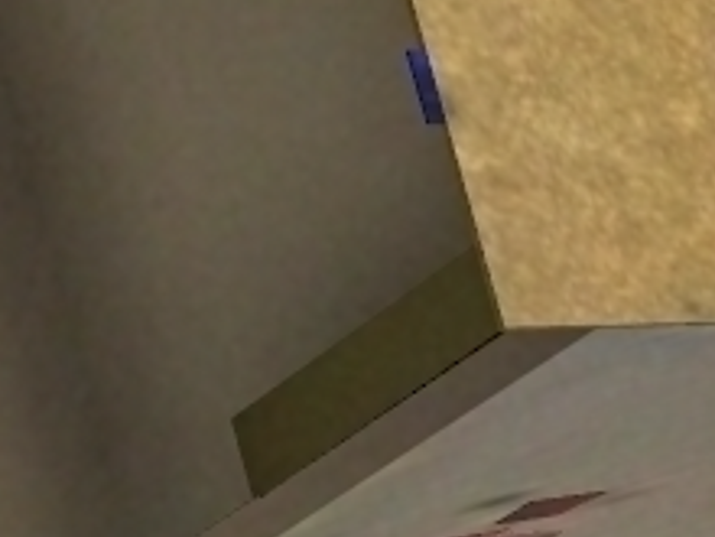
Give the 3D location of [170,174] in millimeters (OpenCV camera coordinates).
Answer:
(-60, -30, 2350)

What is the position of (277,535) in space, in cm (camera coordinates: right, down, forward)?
(-2.5, 8.4, 230.9)

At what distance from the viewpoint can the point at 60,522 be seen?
2.393 metres

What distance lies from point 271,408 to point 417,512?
0.194 feet

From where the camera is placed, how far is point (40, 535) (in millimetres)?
2400

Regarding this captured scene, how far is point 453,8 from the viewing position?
220.4cm

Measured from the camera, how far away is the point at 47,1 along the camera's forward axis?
239.8 cm

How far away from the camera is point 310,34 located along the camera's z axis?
2.298m

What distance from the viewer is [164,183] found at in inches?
92.62

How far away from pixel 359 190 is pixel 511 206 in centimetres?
10.5

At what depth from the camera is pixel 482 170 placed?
218.4cm

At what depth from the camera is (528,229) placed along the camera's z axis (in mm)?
2186

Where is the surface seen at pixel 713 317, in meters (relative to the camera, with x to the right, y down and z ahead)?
(0.108, 0.015, 2.218)

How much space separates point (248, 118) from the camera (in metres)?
2.321
